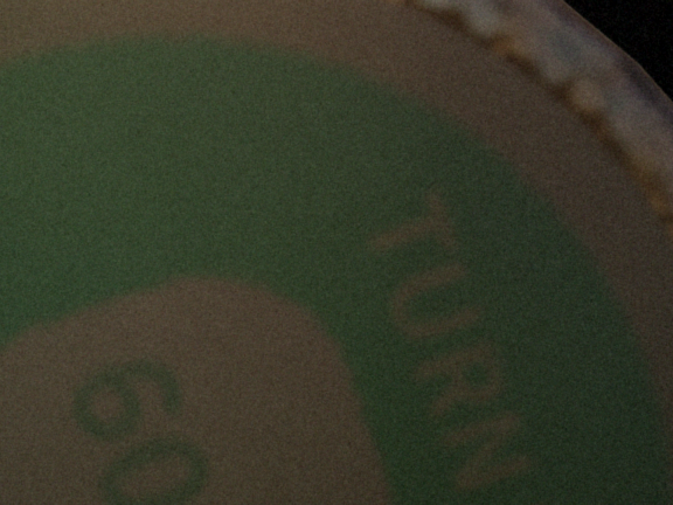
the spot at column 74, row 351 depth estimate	6.6 centimetres.
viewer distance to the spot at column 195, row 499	6.6 centimetres.
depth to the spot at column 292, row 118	6.7 centimetres.
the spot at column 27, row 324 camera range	6.6 centimetres.
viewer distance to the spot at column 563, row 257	6.8 centimetres.
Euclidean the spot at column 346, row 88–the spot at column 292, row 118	0.4 centimetres.
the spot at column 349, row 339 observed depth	6.7 centimetres.
